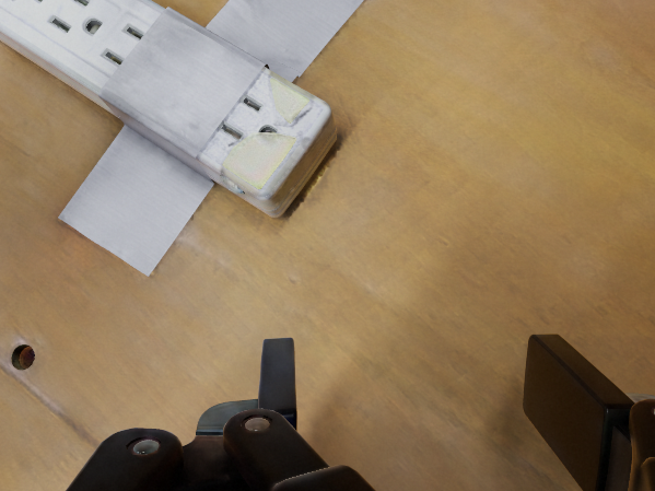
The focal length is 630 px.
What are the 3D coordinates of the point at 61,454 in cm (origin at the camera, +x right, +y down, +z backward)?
(-9.9, 7.8, -23.1)

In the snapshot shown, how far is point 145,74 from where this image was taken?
232mm

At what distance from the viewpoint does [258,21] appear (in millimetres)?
265

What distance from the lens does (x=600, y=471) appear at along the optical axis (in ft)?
0.414

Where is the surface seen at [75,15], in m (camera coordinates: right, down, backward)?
(-0.098, -0.090, -0.242)

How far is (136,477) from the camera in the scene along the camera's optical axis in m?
0.094

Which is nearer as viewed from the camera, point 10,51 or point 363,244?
point 363,244

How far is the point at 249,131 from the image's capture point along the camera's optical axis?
22.5 cm

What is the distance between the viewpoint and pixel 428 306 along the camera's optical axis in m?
0.234

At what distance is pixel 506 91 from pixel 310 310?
0.377 feet

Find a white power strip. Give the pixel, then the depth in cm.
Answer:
[63,35], 24.0 cm

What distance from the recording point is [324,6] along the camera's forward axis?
0.264 metres

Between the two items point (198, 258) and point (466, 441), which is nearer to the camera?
point (466, 441)

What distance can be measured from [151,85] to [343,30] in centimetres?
8.4

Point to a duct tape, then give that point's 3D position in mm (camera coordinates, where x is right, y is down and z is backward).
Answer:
(179,54), at (-55, -71, -233)

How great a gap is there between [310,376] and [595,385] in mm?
119

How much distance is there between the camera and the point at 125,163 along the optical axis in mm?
255

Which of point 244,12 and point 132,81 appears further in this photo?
point 244,12

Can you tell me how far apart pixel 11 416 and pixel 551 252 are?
21.2 cm
